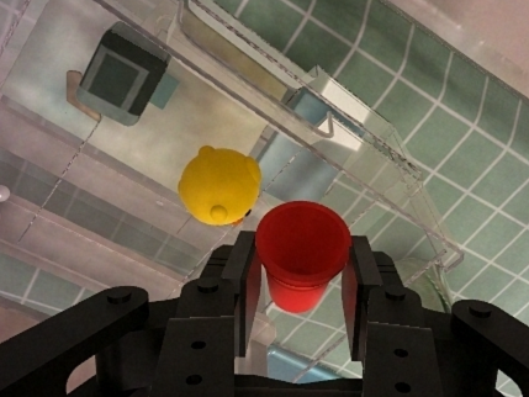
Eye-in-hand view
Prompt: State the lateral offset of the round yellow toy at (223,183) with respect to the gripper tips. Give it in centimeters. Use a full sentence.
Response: The lateral offset of the round yellow toy at (223,183) from the gripper fingertips is 3.2cm left.

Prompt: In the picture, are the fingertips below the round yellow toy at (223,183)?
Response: Yes.

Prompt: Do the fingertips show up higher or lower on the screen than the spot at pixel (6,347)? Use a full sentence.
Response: The fingertips are higher in the picture.

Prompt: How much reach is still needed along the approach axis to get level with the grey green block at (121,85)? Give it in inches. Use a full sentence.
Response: Along the tool axis, the grey green block at (121,85) sits beyond the tool tip by 1.5in.

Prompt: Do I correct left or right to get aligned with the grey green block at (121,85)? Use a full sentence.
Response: The side of the gripper that the grey green block at (121,85) is on is the left.

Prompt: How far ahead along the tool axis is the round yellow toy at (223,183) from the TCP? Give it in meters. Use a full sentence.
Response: Counting only the direction the gripper points, the round yellow toy at (223,183) is ahead of the jaw tips by 0.049m.

